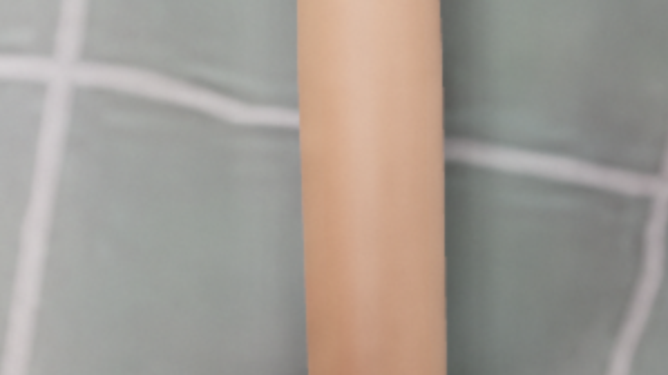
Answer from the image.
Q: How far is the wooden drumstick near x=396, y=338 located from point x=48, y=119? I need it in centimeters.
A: Looks like 5.7 centimetres.
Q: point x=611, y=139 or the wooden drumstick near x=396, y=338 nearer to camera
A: It's the wooden drumstick near x=396, y=338.
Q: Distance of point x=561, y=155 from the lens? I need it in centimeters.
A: Its depth is about 17.3 centimetres.
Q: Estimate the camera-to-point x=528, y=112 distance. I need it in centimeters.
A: Around 17.1 centimetres.
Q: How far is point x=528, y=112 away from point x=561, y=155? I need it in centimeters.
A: I get 0.7 centimetres.
